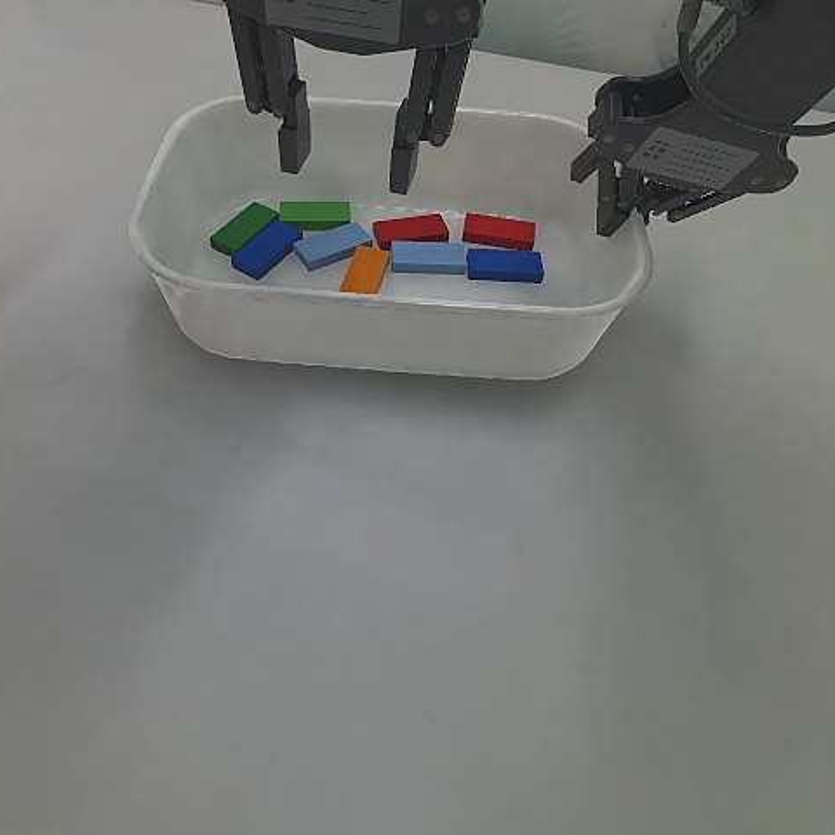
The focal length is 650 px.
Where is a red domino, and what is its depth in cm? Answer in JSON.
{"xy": [522, 230], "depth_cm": 39.0}
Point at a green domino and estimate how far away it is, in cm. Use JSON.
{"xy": [317, 214], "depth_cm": 39.1}
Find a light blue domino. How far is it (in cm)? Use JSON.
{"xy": [333, 244], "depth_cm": 37.6}
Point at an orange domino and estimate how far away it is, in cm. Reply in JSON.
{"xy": [369, 275], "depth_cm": 36.1}
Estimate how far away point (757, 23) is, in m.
0.22
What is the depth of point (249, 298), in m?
0.28
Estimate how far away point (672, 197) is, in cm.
30.6
